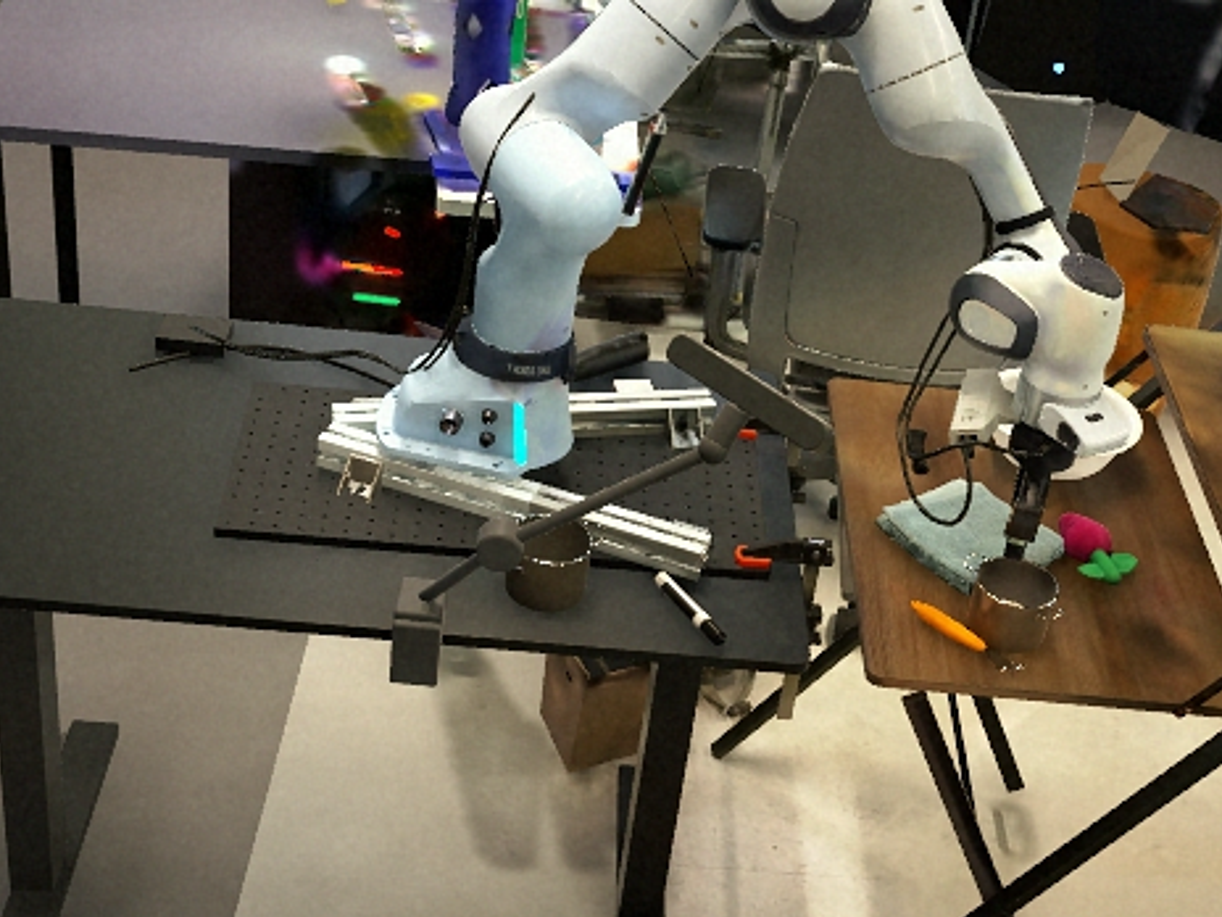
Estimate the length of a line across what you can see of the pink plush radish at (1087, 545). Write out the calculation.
Physical size ≈ 10.5 cm
Edges: (1061, 519), (1121, 579)
Size in the image = √((1121 − 1061)² + (579 − 519)²) = 85 px
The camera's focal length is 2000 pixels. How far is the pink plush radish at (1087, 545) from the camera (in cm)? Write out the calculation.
Depth = focal length × physical size ÷ size in the image = 2000 × 10.5 ÷ 85 = 247.1 cm
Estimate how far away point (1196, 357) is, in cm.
257.6
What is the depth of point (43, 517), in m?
2.15
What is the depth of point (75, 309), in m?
2.52
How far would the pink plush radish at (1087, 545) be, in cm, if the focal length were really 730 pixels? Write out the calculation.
Depth = focal length × physical size ÷ size in the image = 730 × 10.5 ÷ 85 = 90.2 cm
